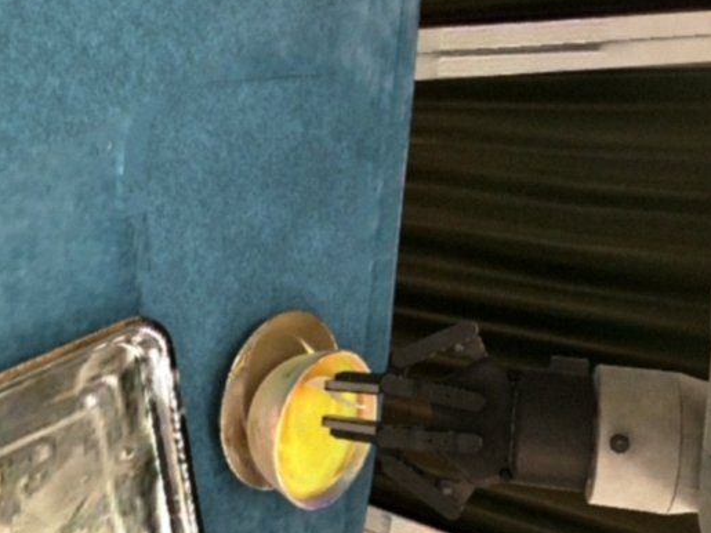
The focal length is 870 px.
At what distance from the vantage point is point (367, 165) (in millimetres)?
754

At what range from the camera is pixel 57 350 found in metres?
0.51

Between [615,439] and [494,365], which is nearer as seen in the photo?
[615,439]

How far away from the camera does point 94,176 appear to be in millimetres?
532

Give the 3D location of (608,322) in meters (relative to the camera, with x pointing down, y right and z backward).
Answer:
(0.055, 0.247, -0.858)

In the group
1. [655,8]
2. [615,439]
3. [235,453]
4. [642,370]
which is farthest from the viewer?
[655,8]

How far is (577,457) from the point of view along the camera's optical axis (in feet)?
1.73

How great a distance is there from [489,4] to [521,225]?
228 millimetres

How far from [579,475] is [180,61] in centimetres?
36.8

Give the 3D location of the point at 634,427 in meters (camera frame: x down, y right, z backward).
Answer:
(0.095, 0.164, -0.516)

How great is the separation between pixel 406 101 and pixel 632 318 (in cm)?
30.3

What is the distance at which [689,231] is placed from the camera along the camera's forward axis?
80.4cm

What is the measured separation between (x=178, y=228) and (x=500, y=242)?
0.43 meters

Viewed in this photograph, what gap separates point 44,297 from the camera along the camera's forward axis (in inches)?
20.23

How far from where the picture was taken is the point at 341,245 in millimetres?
739

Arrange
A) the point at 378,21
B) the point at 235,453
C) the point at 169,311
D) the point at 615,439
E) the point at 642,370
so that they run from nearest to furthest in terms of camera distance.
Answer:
the point at 615,439
the point at 642,370
the point at 169,311
the point at 235,453
the point at 378,21

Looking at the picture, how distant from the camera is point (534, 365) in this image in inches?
35.64

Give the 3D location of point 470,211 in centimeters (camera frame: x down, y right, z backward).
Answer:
(-5.9, 12.4, -94.1)

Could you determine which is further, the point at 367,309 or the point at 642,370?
the point at 367,309

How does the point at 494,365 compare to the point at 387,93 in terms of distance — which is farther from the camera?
the point at 387,93

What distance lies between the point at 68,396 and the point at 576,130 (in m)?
0.56

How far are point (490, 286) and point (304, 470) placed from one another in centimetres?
36.5

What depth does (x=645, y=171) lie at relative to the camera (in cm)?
82.9
